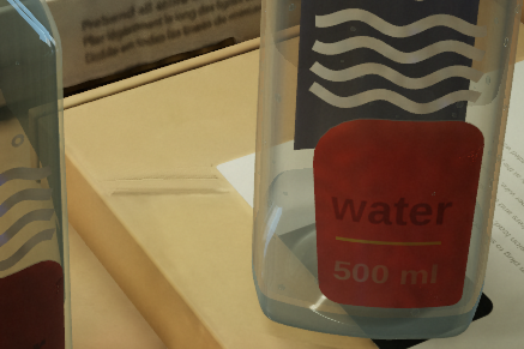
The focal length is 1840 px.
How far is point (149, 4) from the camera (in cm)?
60.5
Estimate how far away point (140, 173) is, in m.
0.531
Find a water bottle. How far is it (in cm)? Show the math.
Location: (361, 184)
Edge pixels: (256, 106), (508, 116)
Size in pixels = sqrt((508 - 256)**2 + (116 - 106)**2) = 252 px
Actual size ~ 6.0 cm
Distance from the camera = focal length * actual size / size in pixels = 1840 * 6.0 / 252 = 43.8 cm
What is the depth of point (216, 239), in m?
0.508
